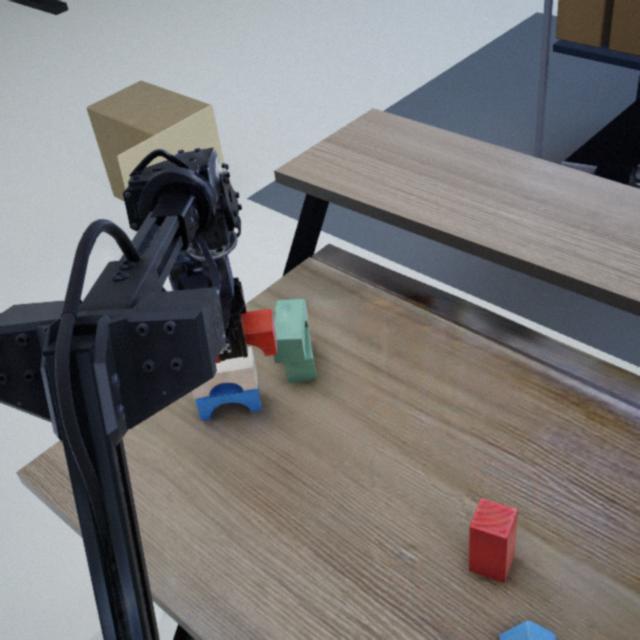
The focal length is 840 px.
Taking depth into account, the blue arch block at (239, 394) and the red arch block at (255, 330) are 10.2 cm apart.
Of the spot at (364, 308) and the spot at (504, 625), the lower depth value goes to the spot at (504, 625).
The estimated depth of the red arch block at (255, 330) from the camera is 71.7 cm.
